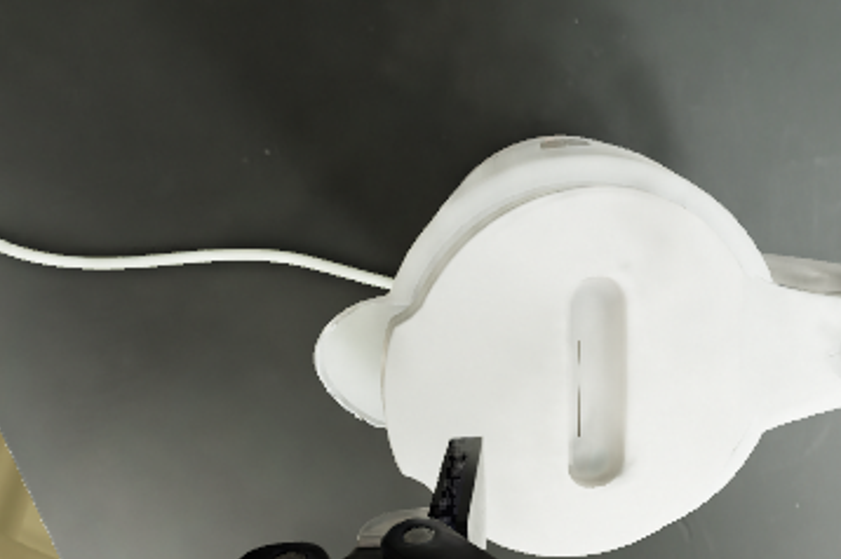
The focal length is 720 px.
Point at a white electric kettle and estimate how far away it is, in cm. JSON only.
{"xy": [574, 344], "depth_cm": 20.3}
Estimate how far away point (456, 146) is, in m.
0.379
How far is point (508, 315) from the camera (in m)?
0.187
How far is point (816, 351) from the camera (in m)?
0.213
